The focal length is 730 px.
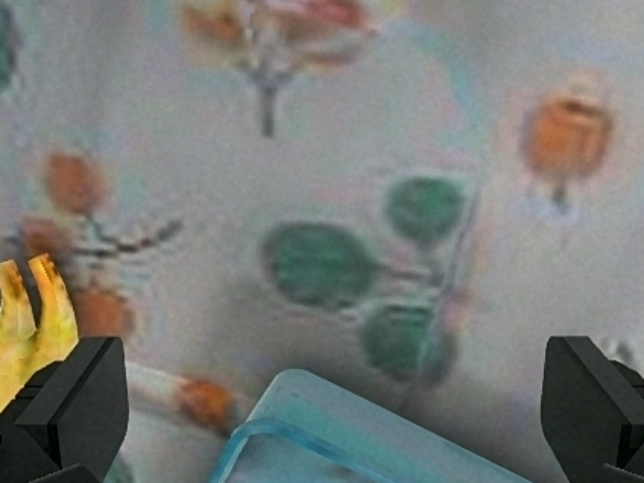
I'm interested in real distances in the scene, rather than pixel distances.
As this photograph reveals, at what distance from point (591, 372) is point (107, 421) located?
88mm

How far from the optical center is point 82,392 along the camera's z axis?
0.399 feet

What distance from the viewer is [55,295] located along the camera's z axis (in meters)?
0.246

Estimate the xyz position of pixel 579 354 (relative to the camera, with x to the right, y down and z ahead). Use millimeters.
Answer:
(47, 21, 134)

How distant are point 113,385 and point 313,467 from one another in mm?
143

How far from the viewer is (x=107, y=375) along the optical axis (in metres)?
0.135

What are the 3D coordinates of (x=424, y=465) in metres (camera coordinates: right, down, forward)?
(0.032, 0.070, 0.228)

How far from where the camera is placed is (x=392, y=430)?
23.7cm

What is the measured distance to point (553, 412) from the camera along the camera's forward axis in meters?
0.142

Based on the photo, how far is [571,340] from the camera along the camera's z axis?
14.0cm

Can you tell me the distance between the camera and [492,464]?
0.246 metres

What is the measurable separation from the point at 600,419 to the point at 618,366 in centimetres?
2.3

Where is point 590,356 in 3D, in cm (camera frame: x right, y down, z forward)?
(4.9, 2.1, 13.3)

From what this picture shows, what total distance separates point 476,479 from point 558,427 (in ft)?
0.339

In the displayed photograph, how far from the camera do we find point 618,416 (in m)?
0.112

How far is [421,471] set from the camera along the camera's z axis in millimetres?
224

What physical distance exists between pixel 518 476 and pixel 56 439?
180mm
